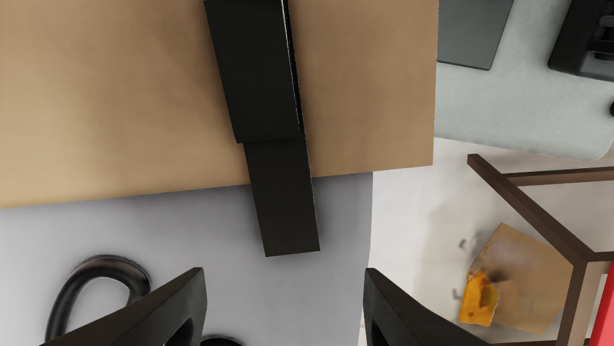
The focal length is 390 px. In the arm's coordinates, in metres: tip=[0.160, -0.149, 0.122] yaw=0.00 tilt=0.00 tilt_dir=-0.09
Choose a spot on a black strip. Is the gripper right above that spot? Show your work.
Black strip: at (258, 91)
Where the gripper would land: (290, 210)
Gap right in the image ~ -0.010 m
Gap up in the image ~ 0.050 m
Image right, in the arm's axes = (cos(yaw), sin(yaw)) = (cos(0.00), sin(0.00)) = (1.000, 0.000)
Image up, in the arm's axes = (-sin(yaw), cos(yaw)) = (0.000, 1.000)
Move = gap right * image right + gap up * image up = -0.010 * (1.000, 0.000) + 0.050 * (0.000, 1.000) = (-0.010, 0.050) m
Target = tip + move = (0.160, -0.149) + (-0.010, 0.050) = (0.150, -0.099) m
Distance to move = sqrt((-0.010)**2 + 0.050**2) = 0.051 m
Lined up (within 0.02 m)? 0.051 >= 0.02, so no
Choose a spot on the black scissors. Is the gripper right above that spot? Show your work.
Black scissors: at (54, 330)
Where the gripper would land: (290, 210)
Gap right in the image ~ -0.113 m
Gap up in the image ~ -0.065 m
Image right, in the arm's axes = (cos(yaw), sin(yaw)) = (cos(0.00), sin(0.00)) = (1.000, 0.000)
Image up, in the arm's axes = (-sin(yaw), cos(yaw)) = (0.000, 1.000)
Move = gap right * image right + gap up * image up = -0.113 * (1.000, 0.000) + (-0.065) * (0.000, 1.000) = (-0.113, -0.065) m
Target = tip + move = (0.160, -0.149) + (-0.113, -0.065) = (0.047, -0.214) m
Distance to move = sqrt((-0.113)**2 + (-0.065)**2) = 0.130 m
Lined up (within 0.02 m)? 0.130 >= 0.02, so no
